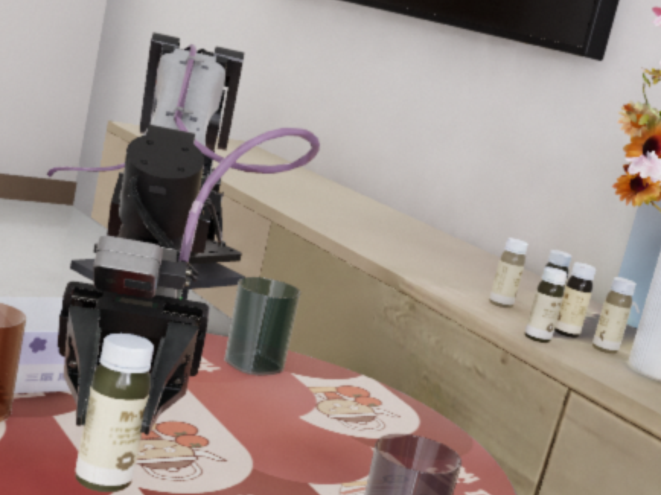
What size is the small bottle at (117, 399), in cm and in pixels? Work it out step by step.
True span ≈ 10.8 cm
Edge pixels: (101, 491), (130, 333)
Span in the image = √((130 - 101)² + (491 - 333)²) = 161 px
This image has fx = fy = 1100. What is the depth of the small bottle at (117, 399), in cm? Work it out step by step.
Depth = focal length · true span / span in the image = 1100 · 10.8 / 161 = 73.8 cm
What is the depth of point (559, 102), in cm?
201.2
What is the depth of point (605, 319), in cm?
157.2
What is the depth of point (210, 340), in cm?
125.1
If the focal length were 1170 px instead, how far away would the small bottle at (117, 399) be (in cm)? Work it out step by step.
Depth = focal length · true span / span in the image = 1170 · 10.8 / 161 = 78.5 cm
